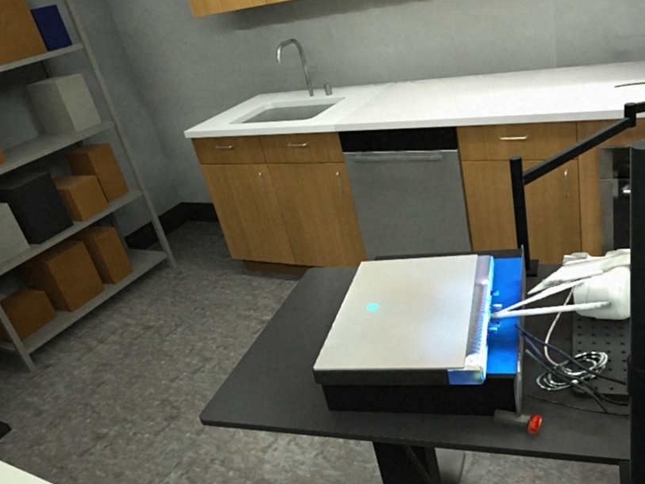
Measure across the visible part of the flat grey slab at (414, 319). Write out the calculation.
True size ≈ 29.9 cm
Edges: (335, 319), (489, 319)
Apparent size = 489 - 335 = 154 px
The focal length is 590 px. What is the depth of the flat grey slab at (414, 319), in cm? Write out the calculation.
Distance = focal length · true size / apparent size = 590 · 29.9 / 154 = 114.6 cm
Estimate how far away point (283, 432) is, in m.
1.124
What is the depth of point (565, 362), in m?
1.074
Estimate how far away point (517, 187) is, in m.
1.330
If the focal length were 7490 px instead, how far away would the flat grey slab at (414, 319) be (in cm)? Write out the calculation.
Distance = focal length · true size / apparent size = 7490 · 29.9 / 154 = 1454.2 cm
